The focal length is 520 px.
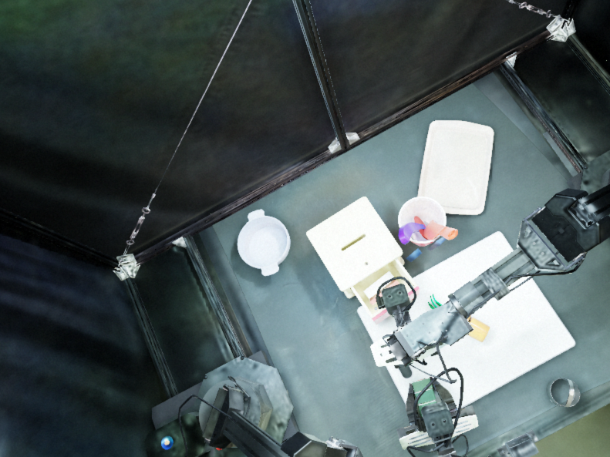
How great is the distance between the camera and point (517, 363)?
103.1 cm

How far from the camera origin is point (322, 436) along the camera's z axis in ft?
3.538

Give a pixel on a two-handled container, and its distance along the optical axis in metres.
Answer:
[256,242], 1.223 metres

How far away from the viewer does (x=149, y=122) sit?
0.872 metres

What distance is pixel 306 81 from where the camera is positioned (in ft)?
3.168

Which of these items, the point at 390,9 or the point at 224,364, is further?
the point at 224,364

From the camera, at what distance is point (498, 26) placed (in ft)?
3.617

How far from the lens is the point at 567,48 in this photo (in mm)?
1201

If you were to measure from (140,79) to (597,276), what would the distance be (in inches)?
37.56

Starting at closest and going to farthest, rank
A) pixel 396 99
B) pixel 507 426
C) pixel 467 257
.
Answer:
1. pixel 507 426
2. pixel 467 257
3. pixel 396 99

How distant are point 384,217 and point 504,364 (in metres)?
0.403

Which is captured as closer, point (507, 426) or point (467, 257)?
point (507, 426)

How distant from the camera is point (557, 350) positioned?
3.353 feet

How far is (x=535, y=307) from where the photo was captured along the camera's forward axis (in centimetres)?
105.3

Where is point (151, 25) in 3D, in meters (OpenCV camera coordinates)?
(-0.205, -0.272, 0.702)

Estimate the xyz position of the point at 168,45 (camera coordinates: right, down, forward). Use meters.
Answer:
(-0.193, -0.261, 0.744)

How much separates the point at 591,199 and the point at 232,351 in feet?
2.540

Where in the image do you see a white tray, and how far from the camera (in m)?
(454, 176), 1.168 m

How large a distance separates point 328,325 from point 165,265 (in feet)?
1.384
